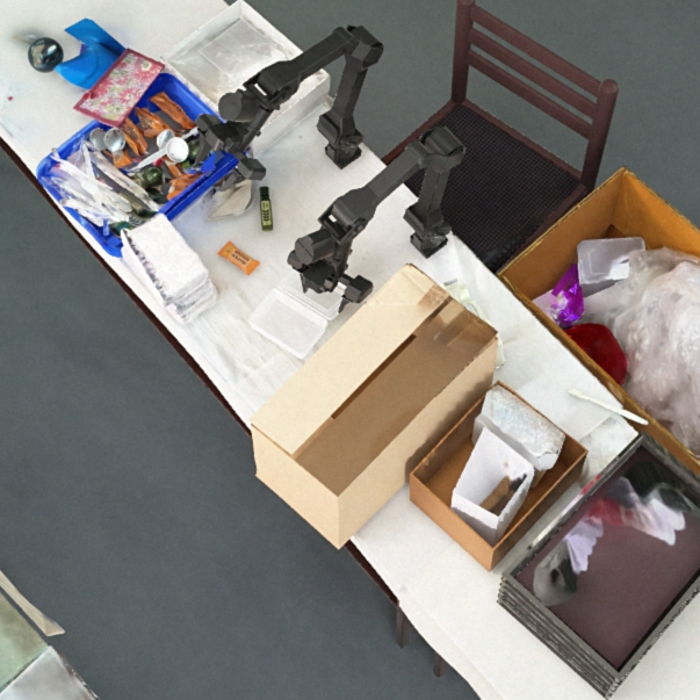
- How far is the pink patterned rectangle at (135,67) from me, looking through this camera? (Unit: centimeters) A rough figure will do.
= 368
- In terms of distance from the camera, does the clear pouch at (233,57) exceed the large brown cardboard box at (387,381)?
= Yes
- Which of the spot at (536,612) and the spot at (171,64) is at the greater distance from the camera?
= spot at (171,64)
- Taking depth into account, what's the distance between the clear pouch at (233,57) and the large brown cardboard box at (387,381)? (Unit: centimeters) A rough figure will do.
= 104
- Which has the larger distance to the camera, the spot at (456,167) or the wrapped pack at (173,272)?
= spot at (456,167)
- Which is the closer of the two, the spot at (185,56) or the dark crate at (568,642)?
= dark crate at (568,642)
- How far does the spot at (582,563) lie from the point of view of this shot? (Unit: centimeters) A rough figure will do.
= 304
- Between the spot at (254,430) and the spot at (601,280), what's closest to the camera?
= spot at (254,430)
